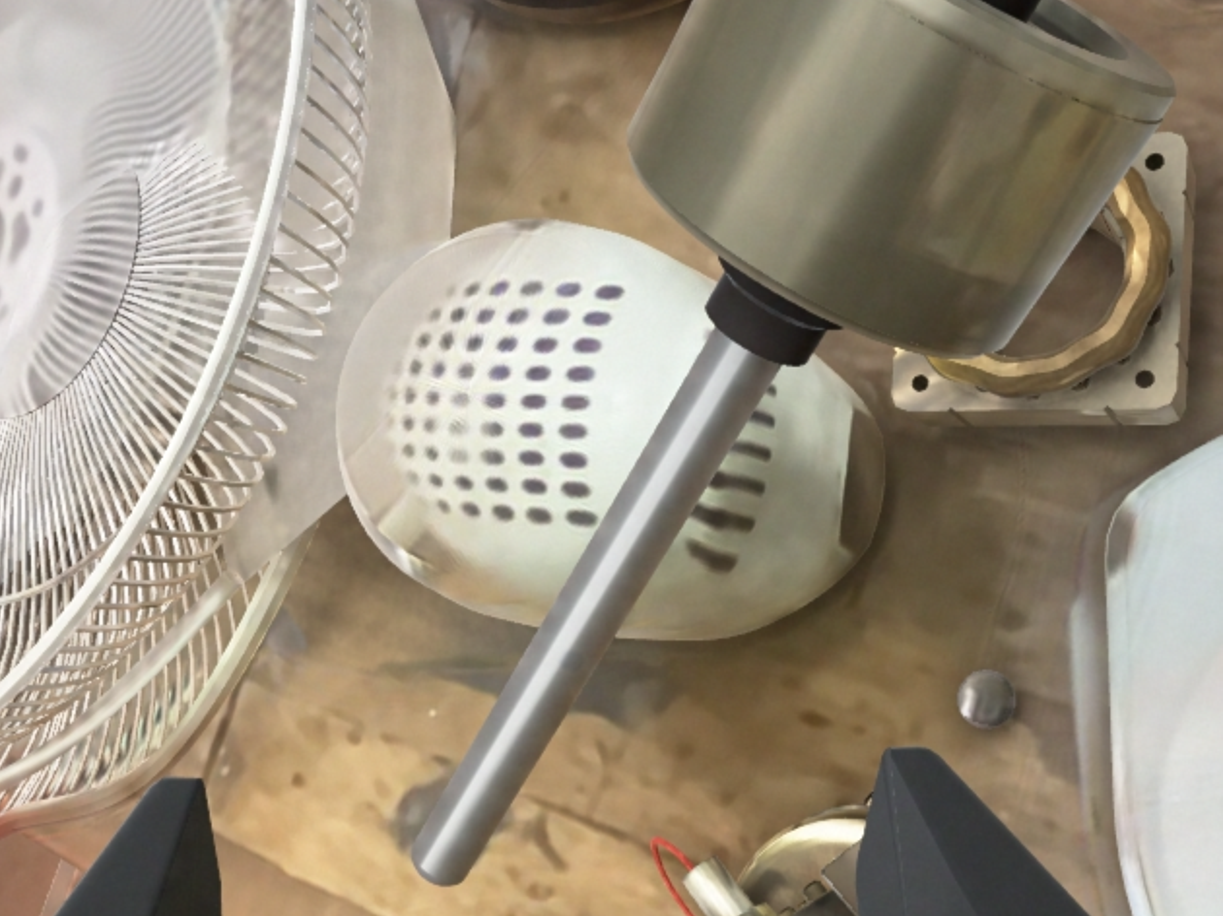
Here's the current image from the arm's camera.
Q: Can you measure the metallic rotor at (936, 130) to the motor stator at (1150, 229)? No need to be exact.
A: That's roughly 30 cm.
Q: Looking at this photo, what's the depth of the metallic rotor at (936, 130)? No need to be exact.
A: Maybe 13 cm.
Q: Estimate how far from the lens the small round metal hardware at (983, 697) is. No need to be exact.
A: Around 45 cm.
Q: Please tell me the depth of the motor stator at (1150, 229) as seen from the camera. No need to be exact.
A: Estimated at 40 cm.
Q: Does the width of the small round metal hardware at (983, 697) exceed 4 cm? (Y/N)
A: N
